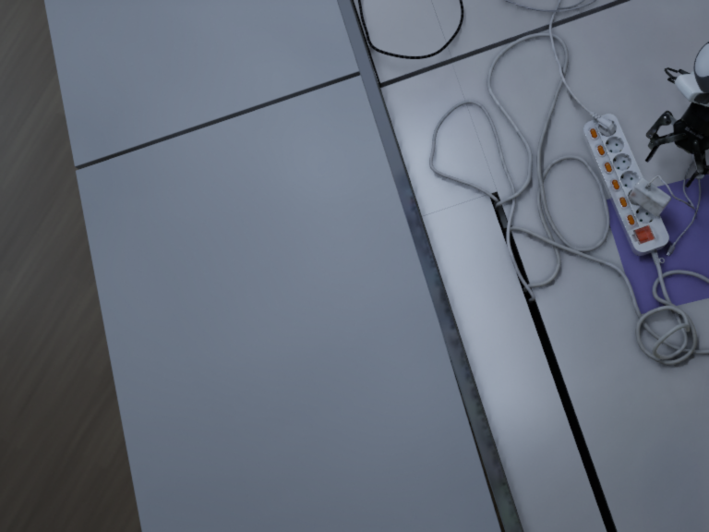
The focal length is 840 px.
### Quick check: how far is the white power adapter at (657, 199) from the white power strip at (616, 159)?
Looks like 17cm.

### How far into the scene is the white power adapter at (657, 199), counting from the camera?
169cm or so.

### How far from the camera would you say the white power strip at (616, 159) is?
182cm or so.

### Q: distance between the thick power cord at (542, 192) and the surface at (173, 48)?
Close to 99cm.

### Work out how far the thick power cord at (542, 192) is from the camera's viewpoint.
The depth is 184cm.

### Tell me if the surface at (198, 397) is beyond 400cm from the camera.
No.

